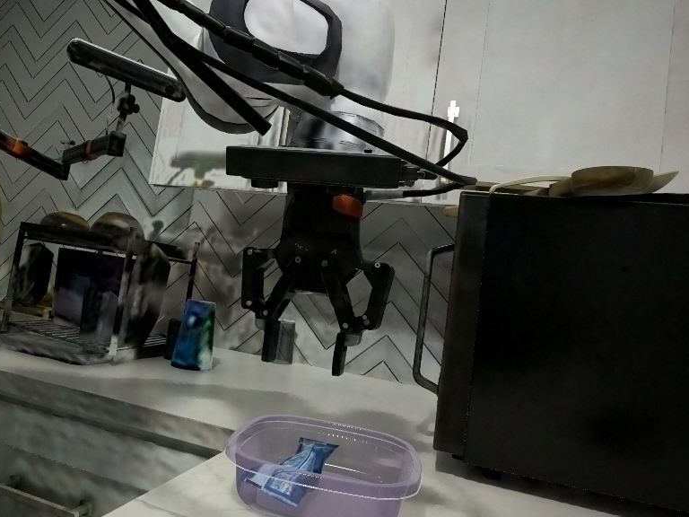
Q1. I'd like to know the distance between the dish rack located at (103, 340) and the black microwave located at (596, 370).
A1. 822 mm

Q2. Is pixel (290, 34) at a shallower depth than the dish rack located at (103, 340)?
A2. Yes

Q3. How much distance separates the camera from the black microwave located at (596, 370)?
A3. 522 mm

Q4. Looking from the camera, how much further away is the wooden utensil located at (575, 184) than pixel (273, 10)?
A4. 159 mm

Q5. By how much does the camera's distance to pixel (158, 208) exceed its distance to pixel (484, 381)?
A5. 867 mm

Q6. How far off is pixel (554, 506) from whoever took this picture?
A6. 513 mm

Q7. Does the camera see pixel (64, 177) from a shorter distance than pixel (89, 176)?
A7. Yes

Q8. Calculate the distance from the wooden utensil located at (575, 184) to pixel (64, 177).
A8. 860 mm

